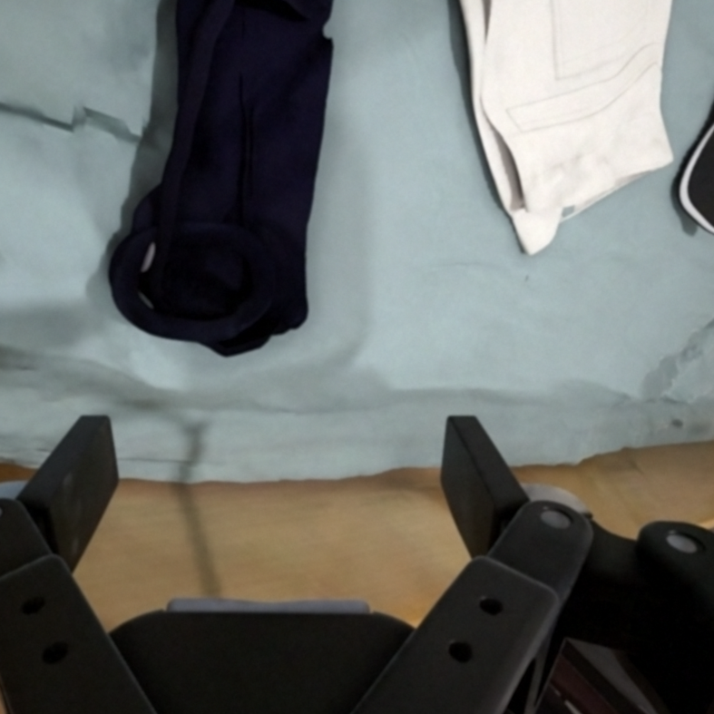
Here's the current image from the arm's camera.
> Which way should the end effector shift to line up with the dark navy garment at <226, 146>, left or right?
Left
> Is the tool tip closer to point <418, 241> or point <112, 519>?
Point <112, 519>
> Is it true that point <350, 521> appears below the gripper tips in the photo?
Yes
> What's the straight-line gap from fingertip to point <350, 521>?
315 mm
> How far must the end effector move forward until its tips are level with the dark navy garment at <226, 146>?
169 mm
